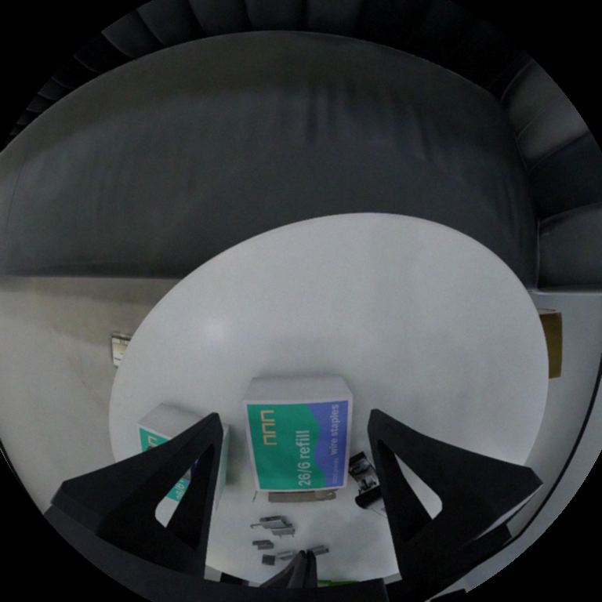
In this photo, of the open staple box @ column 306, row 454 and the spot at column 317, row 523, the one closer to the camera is the open staple box @ column 306, row 454.
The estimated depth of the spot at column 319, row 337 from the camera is 13.6 centimetres.
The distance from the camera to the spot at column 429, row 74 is 21.8 centimetres.
